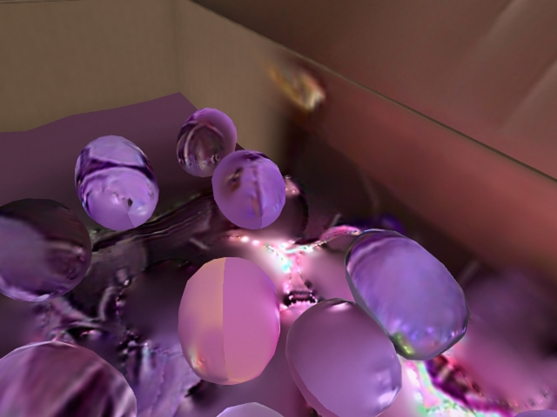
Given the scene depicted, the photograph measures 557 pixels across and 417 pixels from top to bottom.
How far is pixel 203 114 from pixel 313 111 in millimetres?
59

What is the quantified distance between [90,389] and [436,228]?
0.429 ft

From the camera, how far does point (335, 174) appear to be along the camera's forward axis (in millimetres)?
180

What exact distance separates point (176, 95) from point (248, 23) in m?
0.104

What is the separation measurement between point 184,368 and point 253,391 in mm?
25

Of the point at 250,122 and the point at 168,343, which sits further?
the point at 250,122

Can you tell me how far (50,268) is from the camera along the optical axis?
118 mm

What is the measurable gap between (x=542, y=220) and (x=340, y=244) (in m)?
0.081

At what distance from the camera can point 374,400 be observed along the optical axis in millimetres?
98

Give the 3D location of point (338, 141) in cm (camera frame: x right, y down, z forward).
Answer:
(2.8, -3.2, 17.0)

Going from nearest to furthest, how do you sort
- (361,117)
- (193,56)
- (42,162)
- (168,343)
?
(168,343) → (361,117) → (42,162) → (193,56)

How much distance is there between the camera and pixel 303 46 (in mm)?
167

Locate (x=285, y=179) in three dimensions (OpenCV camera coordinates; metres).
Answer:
(0.004, -0.017, 0.203)

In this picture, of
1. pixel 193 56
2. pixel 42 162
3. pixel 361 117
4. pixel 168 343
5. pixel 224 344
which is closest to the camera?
pixel 224 344

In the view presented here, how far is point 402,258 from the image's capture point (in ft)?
0.415

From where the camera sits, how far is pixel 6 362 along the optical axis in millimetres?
88

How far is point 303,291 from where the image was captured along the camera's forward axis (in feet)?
0.499

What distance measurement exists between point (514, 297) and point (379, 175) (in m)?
0.069

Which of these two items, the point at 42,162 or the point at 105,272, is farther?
the point at 42,162

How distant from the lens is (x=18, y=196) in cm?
18.3

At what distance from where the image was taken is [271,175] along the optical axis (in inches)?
6.30

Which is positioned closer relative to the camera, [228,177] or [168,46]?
[228,177]

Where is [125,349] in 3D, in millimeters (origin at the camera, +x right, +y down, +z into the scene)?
(-53, 49, 125)
